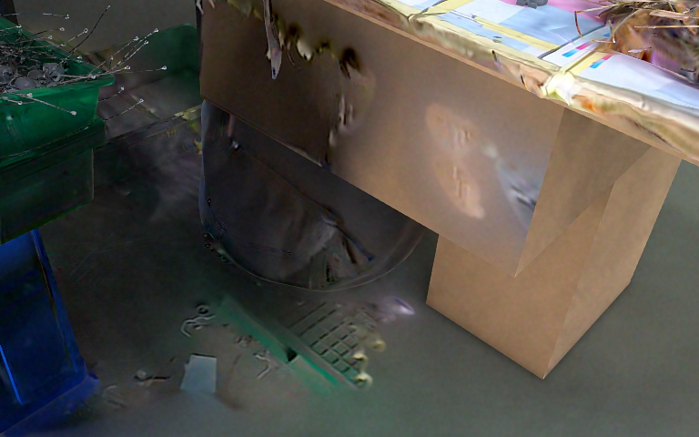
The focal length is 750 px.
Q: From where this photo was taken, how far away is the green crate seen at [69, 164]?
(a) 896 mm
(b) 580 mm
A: a
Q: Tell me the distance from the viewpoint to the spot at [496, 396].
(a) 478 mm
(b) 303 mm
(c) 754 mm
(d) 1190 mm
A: d
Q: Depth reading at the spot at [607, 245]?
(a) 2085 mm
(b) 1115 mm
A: b
